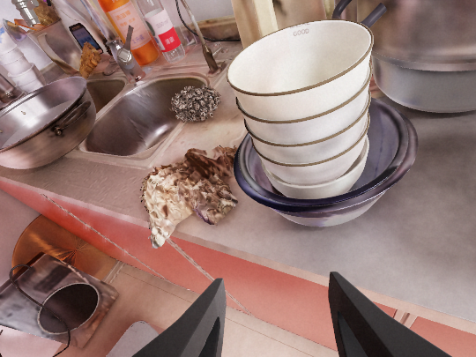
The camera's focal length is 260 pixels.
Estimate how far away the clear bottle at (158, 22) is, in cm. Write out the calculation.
Actual size ≈ 6.2 cm
Opposite edges: (148, 27), (169, 17)
Apparent size = √((169 - 148)² + (27 - 17)²) = 23 px
Depth = focal length · actual size / apparent size = 260 · 6.2 / 23 = 70.1 cm
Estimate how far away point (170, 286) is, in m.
1.23
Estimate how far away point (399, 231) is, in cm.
27.5
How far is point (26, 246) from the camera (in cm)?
101.3
